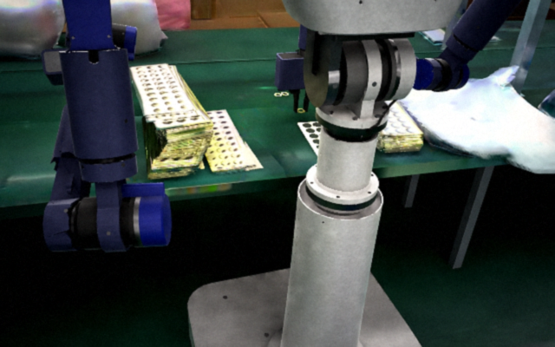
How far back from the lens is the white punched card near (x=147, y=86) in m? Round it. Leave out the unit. 1.20
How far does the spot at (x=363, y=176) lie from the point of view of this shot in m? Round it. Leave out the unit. 0.89
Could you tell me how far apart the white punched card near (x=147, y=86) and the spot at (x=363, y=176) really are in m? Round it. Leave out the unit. 0.59
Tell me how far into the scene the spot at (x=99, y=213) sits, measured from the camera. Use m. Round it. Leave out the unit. 0.60
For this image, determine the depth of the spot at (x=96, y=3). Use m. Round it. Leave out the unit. 0.54
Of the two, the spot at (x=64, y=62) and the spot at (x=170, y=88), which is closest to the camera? spot at (x=64, y=62)
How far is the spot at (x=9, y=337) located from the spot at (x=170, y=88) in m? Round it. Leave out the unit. 1.03
